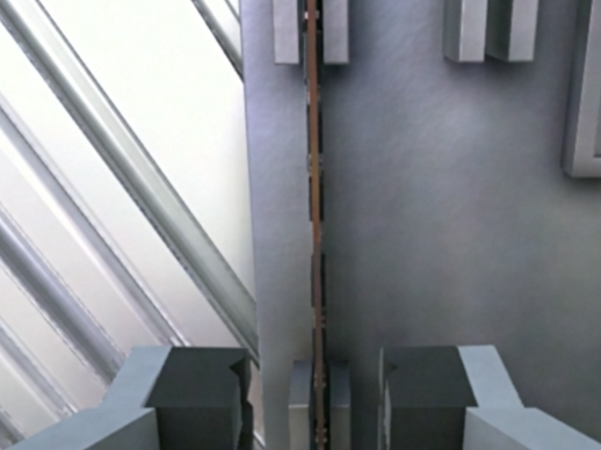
L/R offset from the gripper to the surface at (x=388, y=284): 1.6 centimeters to the right
the ram at (x=320, y=389) ahead of fingertips along the gripper's pointing direction: 4.9 centimeters
gripper advance to level with the surface at (x=388, y=284): 7.9 centimeters
